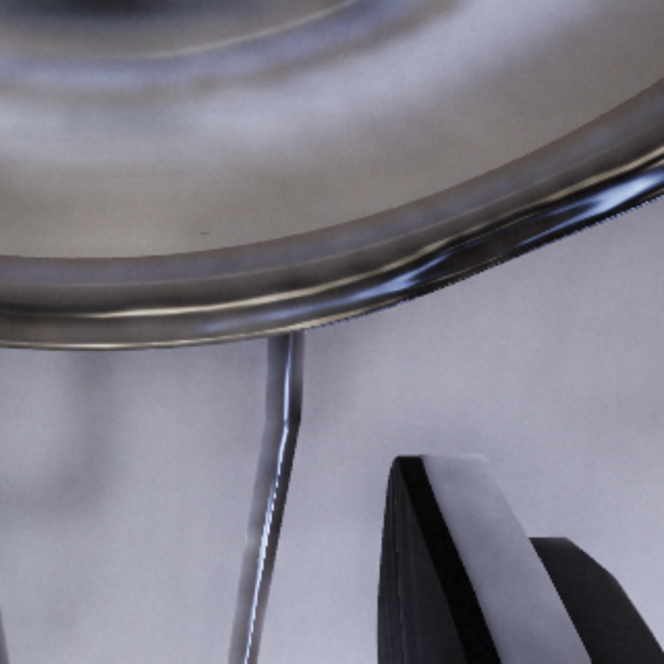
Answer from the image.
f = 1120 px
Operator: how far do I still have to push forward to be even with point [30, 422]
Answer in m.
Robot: 0.013 m
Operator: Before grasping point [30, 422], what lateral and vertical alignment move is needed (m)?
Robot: 0.012 m to the left / 0.004 m up
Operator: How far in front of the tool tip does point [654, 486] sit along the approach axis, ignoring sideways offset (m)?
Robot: 0.015 m
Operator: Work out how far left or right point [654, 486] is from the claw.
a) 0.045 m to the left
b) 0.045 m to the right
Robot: b
